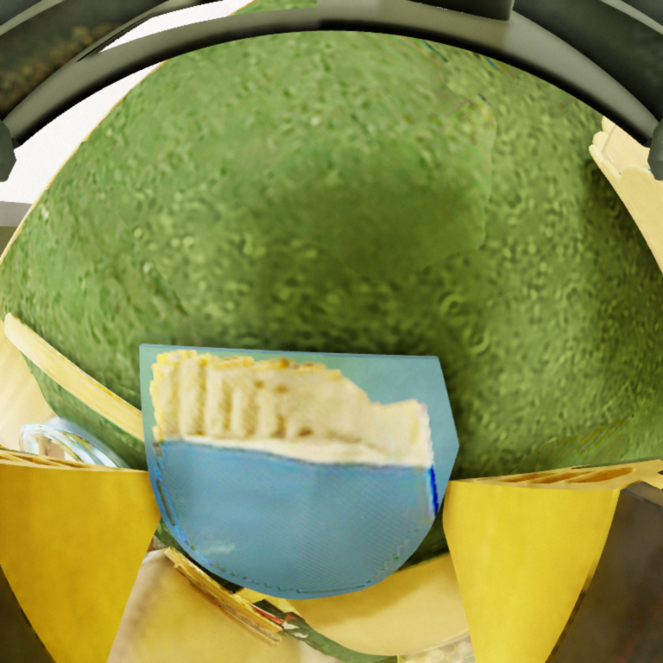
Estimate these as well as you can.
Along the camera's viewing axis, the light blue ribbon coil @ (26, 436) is 79 millimeters out.
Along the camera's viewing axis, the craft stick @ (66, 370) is 75 millimeters out.
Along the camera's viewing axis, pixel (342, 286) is 71 millimeters out.
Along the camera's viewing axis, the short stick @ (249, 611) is 86 millimeters out.
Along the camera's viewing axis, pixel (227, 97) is 62 millimeters out.
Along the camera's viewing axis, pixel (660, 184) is 36 millimeters out.
